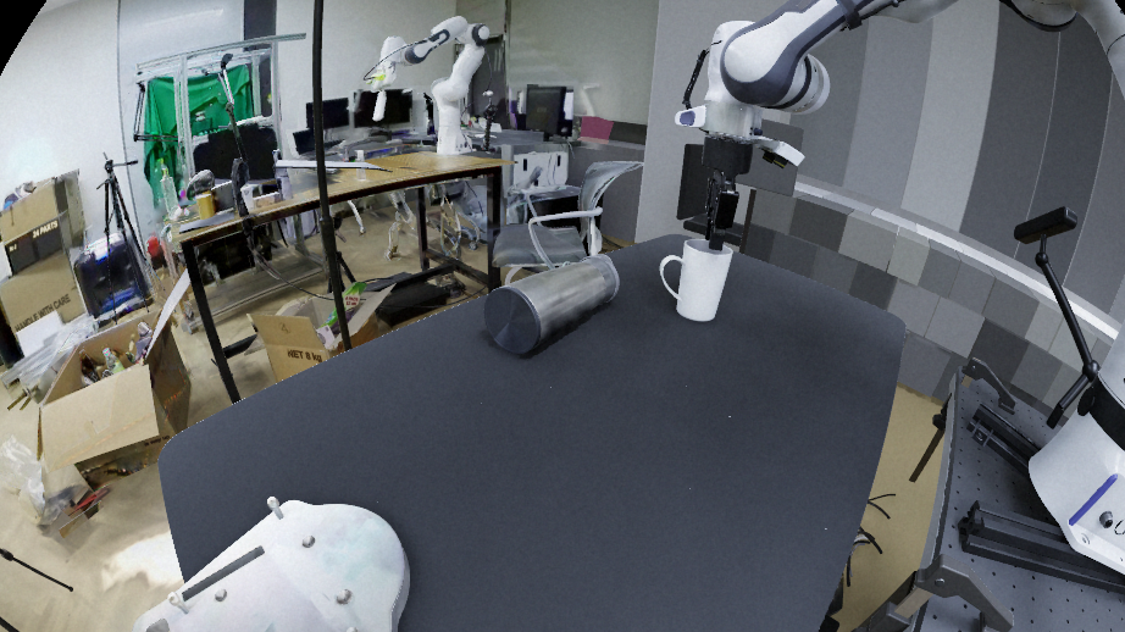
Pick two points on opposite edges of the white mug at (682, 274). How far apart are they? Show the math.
True span ≈ 11.2 cm
Opposite edges: (660, 268), (723, 287)
Span in pixels = √((723 - 660)² + (287 - 268)²) = 66 px
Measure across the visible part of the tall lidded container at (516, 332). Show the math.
True span ≈ 9.1 cm
Opposite edges: (534, 274), (566, 328)
Span in pixels = √((566 - 534)² + (328 - 274)²) = 63 px
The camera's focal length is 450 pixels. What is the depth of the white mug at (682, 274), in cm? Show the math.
Distance = focal length · true span / span in pixels = 450 · 11.2 / 66 = 76.4 cm
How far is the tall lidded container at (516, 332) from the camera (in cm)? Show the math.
Distance = focal length · true span / span in pixels = 450 · 9.1 / 63 = 65.0 cm
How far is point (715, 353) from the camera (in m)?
0.678
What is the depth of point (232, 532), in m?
0.339
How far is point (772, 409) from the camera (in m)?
0.568
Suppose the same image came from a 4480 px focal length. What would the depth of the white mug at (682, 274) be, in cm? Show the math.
Distance = focal length · true span / span in pixels = 4480 · 11.2 / 66 = 760.2 cm
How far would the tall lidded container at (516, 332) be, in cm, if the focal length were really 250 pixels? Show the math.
Distance = focal length · true span / span in pixels = 250 · 9.1 / 63 = 36.1 cm
